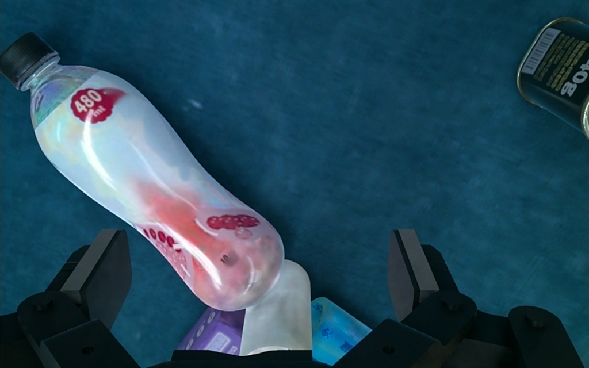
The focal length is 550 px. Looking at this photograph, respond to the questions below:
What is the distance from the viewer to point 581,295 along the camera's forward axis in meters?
0.42

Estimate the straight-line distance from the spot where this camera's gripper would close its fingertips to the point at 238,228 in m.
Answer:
0.16

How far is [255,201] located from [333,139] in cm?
7.2

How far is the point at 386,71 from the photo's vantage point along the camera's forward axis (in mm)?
356

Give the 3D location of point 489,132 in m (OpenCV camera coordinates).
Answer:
(0.131, -0.035, 0.373)

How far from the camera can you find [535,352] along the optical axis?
0.395ft

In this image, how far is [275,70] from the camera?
35.6 centimetres

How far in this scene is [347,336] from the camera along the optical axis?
397mm

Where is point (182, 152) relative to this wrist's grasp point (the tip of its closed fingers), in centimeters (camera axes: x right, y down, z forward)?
(-5.7, -4.0, 15.2)

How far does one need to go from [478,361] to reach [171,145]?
0.24m

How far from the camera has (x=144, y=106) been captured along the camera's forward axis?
1.079ft

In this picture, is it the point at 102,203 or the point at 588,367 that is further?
the point at 588,367

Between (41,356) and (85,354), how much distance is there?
1.5cm

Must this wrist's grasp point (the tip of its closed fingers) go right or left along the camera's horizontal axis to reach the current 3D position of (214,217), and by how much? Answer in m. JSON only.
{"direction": "left", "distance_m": 0.038}

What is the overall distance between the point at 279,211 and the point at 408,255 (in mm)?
241

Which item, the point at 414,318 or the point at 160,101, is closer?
the point at 414,318

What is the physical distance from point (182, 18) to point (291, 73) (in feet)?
0.25

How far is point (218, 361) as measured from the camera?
119 mm

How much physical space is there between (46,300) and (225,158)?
0.820ft

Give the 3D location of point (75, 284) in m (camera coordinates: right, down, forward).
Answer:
(-0.058, 0.027, 0.146)

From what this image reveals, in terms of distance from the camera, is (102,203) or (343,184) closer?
(102,203)

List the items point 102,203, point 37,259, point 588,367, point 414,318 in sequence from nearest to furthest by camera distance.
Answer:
point 414,318 → point 102,203 → point 37,259 → point 588,367

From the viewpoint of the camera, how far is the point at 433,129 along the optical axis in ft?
1.22

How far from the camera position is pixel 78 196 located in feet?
1.29

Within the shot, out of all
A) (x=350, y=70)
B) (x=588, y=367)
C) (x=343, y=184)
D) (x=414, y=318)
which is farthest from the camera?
(x=588, y=367)

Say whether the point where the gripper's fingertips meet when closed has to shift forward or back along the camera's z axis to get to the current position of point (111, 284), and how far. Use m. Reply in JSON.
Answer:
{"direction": "back", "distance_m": 0.023}

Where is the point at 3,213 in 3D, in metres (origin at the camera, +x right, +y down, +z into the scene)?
(-0.210, 0.021, 0.398)
